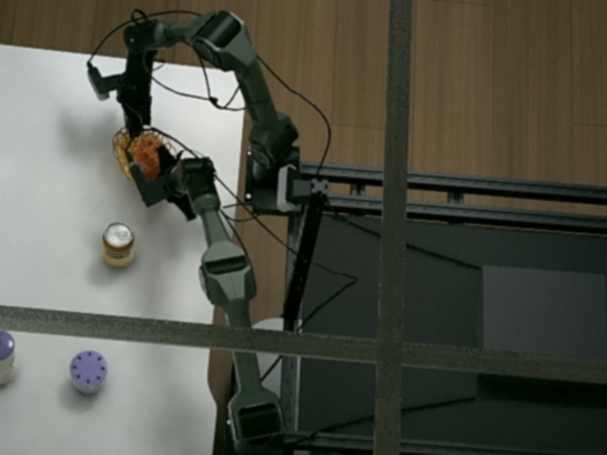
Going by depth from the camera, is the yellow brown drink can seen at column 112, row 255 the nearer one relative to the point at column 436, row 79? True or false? true
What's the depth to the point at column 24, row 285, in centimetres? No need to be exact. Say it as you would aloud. four hundred twenty-five centimetres
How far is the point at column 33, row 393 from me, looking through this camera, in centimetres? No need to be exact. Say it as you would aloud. four hundred fourteen centimetres
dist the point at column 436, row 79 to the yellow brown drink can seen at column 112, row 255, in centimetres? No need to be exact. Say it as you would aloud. one hundred fifty-two centimetres
